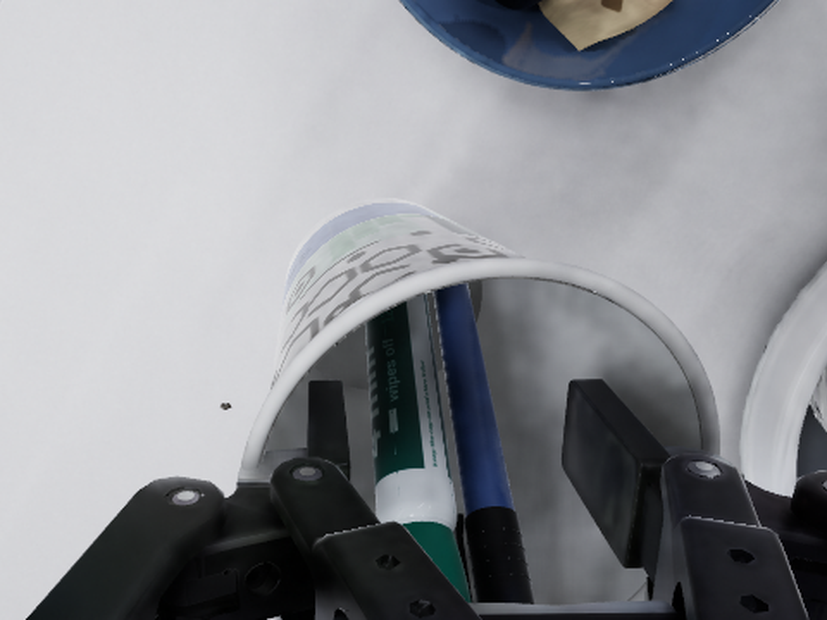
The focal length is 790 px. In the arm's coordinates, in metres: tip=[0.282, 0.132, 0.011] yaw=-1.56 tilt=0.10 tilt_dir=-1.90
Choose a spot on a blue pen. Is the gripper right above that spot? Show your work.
Blue pen: pixel (476, 421)
Spot straight below the gripper: (436, 393)
Gap right in the image: about 0.009 m
Gap up in the image: about -0.006 m
Image right, in the arm's axes = (cos(yaw), sin(yaw)) = (cos(-1.56), sin(-1.56)) = (0.011, -1.000)
Image up, in the arm's axes = (-sin(yaw), cos(yaw)) = (1.000, 0.011)
Move = gap right * image right + gap up * image up = 0.009 * (0.011, -1.000) + (-0.006) * (1.000, 0.011) = (-0.006, -0.009) m
New position = tip + move = (0.282, 0.132) + (-0.006, -0.009) = (0.276, 0.123) m
Length of the move = sqrt((-0.006)^2 + (-0.009)^2) = 0.011 m
Lined up (within 0.02 m)? 0.011 < 0.02, so yes
